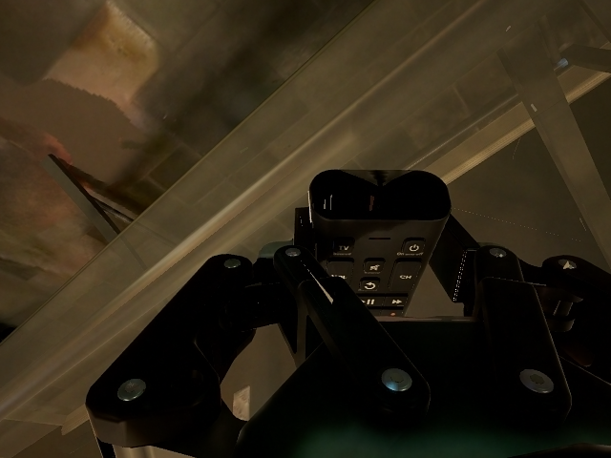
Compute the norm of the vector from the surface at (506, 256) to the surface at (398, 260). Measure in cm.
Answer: 4.2 cm
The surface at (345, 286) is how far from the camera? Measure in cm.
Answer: 9.7 cm
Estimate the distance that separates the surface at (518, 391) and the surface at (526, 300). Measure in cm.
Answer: 3.0 cm
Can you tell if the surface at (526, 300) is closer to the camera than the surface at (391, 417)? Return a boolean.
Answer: false
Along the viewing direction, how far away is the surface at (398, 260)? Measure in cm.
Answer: 15.3 cm
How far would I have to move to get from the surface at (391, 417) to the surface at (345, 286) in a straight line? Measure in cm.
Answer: 3.5 cm
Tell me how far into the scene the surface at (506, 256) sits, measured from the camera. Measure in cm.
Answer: 12.0 cm
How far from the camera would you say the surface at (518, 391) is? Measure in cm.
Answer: 6.9 cm
